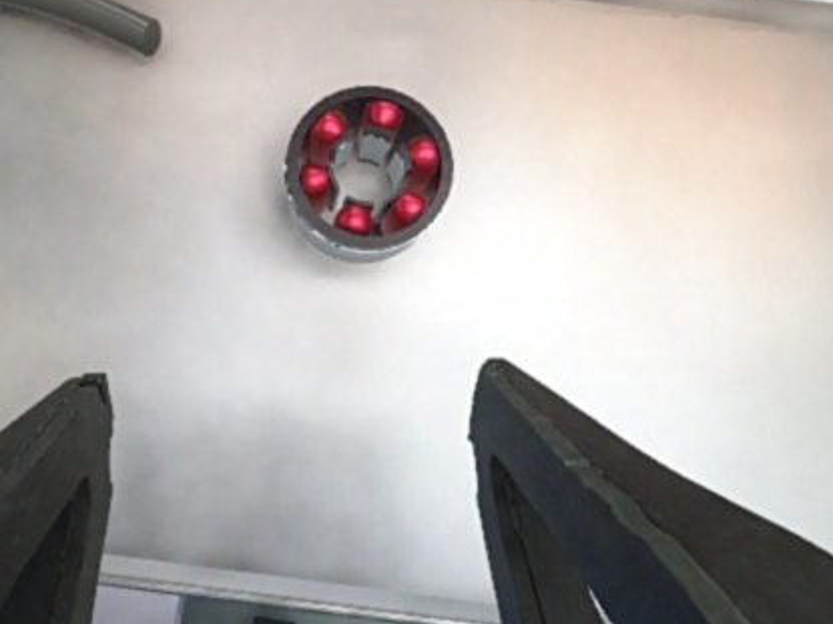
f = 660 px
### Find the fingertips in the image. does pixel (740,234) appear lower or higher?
Higher

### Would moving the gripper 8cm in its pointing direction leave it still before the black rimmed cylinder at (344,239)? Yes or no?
No

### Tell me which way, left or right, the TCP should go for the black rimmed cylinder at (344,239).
Right

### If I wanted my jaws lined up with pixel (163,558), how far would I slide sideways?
2.9cm to the left

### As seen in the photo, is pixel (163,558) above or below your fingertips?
Below

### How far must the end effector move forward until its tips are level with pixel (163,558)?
Approx. 1.7cm

